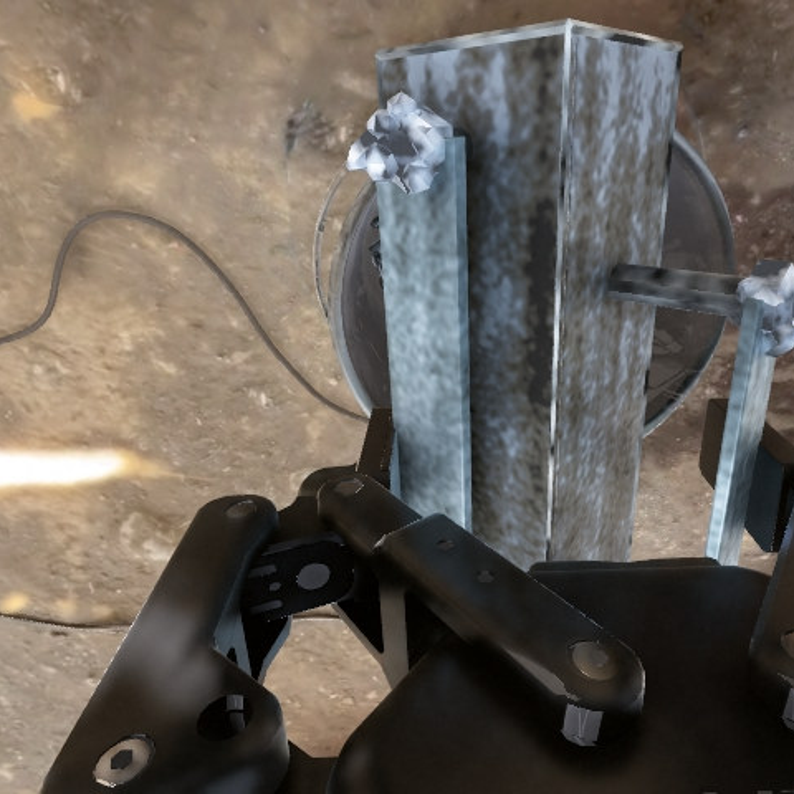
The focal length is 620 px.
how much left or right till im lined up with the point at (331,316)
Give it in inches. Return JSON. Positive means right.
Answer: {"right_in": -4.2}
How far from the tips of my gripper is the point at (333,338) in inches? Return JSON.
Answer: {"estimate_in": 12.6}
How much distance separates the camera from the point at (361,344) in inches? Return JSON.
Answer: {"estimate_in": 20.6}
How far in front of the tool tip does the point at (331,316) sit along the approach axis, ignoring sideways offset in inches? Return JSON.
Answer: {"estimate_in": 11.4}
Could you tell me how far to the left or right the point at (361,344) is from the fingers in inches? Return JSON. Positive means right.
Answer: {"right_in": -3.7}
